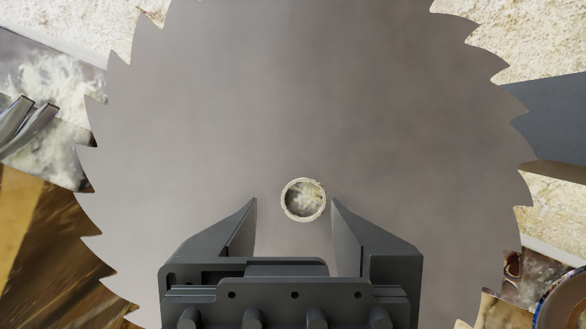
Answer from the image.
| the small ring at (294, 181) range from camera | 20.1 cm |
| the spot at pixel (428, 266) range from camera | 21.0 cm |
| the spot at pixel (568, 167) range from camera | 44.3 cm |
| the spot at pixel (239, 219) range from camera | 15.0 cm |
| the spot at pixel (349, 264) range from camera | 14.2 cm |
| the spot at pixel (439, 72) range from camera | 19.1 cm |
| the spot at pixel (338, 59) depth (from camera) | 19.0 cm |
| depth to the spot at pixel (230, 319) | 9.8 cm |
